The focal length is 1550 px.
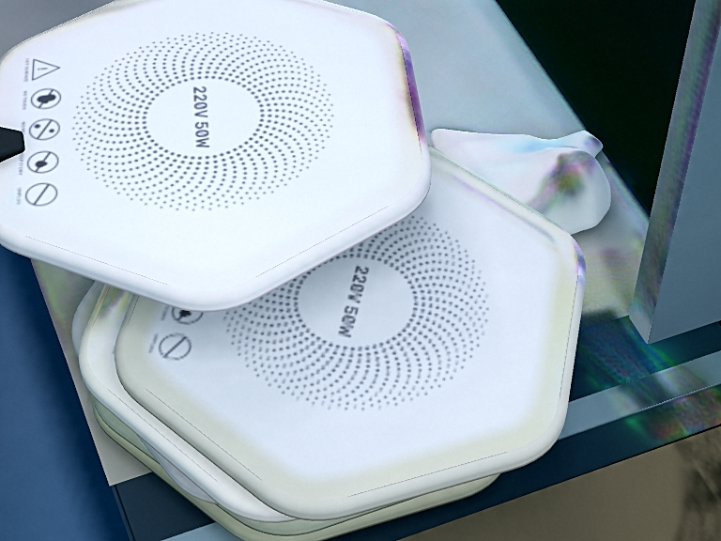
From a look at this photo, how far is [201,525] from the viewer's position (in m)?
0.830

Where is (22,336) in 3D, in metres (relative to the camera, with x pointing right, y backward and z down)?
(-0.419, -1.919, 0.082)

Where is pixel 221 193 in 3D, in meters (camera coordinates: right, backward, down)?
(-0.073, -0.812, -0.040)

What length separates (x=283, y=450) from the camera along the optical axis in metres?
0.774

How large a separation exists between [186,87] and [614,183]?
293 mm

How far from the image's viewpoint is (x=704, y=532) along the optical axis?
2.711 feet

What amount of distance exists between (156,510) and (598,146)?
1.236 feet

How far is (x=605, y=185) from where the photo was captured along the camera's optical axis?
37.99 inches

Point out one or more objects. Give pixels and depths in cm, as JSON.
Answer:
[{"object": "white plastic cover", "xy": [94, 373], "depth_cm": 81.7}]

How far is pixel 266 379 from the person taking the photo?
80.2 cm

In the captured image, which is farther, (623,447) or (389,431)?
(623,447)

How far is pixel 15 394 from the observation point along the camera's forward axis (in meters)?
1.862

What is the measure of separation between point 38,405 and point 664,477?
3.763 ft

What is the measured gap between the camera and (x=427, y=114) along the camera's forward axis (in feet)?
3.392

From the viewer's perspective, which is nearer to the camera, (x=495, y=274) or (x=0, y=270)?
(x=495, y=274)

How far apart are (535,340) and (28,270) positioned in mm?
1280

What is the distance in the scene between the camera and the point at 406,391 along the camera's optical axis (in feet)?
2.618

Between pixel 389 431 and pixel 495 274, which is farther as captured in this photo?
pixel 495 274
